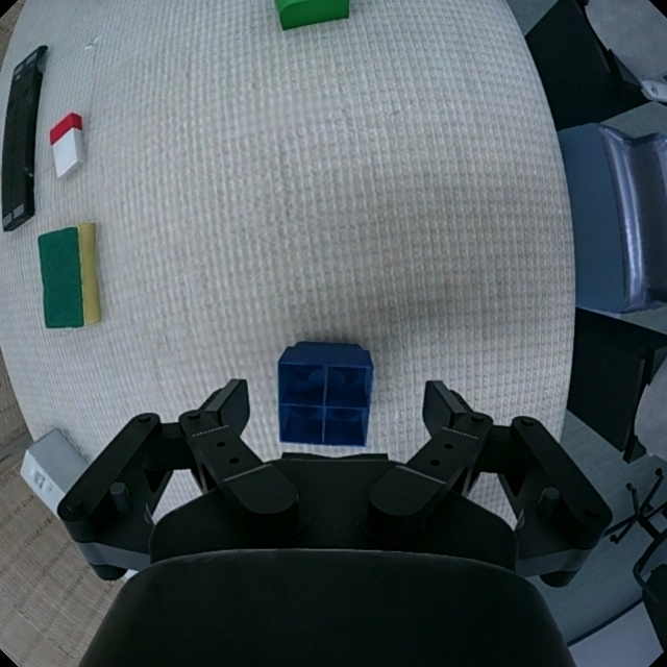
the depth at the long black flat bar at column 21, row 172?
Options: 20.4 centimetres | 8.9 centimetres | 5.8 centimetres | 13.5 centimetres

20.4 centimetres

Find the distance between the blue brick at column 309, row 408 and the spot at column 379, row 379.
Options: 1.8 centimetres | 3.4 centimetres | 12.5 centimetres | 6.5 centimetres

6.5 centimetres

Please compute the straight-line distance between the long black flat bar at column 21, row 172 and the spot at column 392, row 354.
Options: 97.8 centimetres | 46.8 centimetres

46.8 centimetres

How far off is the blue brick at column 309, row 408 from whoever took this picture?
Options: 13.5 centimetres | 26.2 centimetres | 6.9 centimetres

26.2 centimetres

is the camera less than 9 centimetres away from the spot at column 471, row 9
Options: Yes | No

No

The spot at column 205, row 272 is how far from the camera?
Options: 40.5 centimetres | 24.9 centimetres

24.9 centimetres

